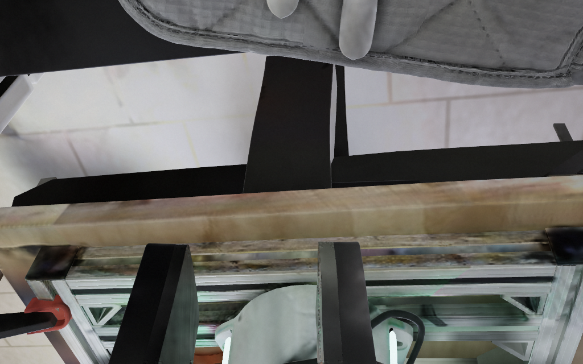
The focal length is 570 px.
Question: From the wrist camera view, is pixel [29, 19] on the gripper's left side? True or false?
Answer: true

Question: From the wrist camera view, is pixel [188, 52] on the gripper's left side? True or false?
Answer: true

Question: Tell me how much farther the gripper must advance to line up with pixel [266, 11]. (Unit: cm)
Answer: The fingertips would come level with pixel [266, 11] after a forward move of 15.6 cm.

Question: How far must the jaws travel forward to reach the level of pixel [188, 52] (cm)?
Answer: The gripper's remaining advance to be level with pixel [188, 52] is 28.7 cm.

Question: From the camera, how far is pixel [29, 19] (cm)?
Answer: The camera sees pixel [29, 19] at a depth of 37.8 cm.

